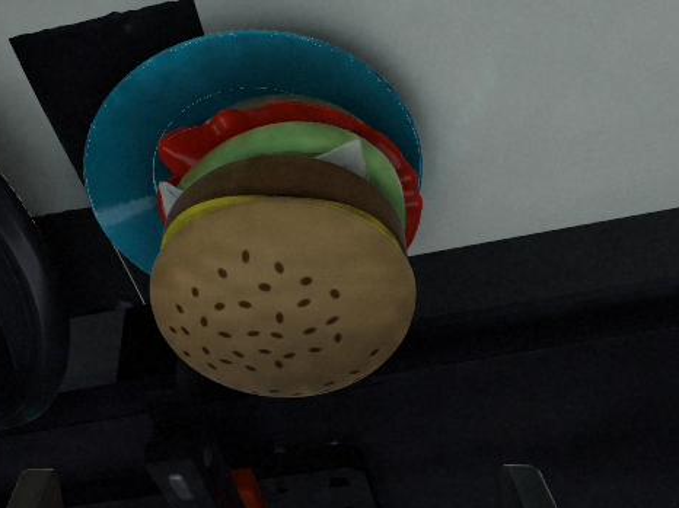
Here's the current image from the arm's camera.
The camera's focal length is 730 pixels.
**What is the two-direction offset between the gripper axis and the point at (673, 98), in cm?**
11.3cm to the right, 5.5cm up

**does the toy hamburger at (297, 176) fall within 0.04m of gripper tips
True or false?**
false

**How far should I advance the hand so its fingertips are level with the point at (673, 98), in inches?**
3.6in

